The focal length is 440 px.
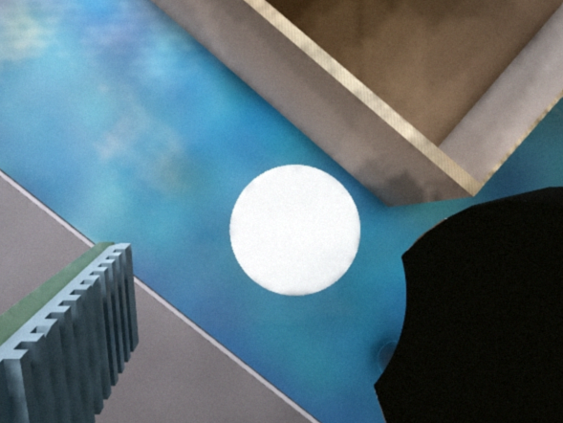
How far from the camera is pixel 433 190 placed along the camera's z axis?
193 millimetres

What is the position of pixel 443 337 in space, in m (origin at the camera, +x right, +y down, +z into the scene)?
(0.006, 0.005, 0.017)

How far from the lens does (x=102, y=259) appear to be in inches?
3.37

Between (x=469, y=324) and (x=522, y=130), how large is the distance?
18.0 centimetres

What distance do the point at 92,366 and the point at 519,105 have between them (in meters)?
0.20

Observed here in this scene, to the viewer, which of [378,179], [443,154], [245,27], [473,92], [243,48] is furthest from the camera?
[473,92]

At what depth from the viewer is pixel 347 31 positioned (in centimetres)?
27.8

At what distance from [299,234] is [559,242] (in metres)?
0.15

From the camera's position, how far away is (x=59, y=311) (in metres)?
0.07

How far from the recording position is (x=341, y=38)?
27.8 cm

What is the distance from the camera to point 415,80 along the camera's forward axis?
27.8 centimetres

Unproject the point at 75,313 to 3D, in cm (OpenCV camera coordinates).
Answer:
(-3.2, 1.6, 6.9)

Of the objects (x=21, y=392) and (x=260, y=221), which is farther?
(x=260, y=221)

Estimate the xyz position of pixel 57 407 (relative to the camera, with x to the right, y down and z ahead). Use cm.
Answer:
(-3.2, 2.8, 6.4)

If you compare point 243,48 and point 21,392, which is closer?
point 21,392

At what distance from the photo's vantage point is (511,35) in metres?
0.28

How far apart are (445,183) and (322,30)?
150mm

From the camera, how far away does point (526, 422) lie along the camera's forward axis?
0.02 metres

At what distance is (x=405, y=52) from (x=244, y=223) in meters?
0.18

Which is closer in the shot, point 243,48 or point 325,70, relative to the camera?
point 325,70

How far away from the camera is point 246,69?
24.9 cm

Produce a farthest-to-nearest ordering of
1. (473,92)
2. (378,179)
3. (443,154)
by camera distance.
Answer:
(473,92) > (378,179) > (443,154)
